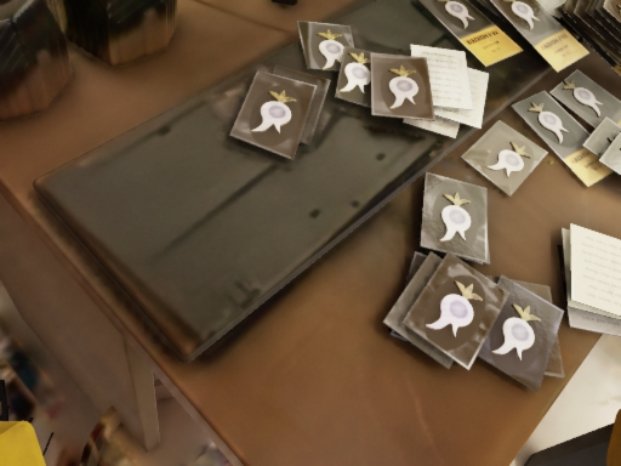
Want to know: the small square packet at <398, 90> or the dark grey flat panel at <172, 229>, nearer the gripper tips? the dark grey flat panel
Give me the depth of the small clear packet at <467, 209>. 356 mm
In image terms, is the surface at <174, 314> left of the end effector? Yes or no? yes
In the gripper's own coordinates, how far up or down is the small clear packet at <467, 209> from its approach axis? 67 mm down
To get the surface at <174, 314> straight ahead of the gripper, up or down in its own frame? down
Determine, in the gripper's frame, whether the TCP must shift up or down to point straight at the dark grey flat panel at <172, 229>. down
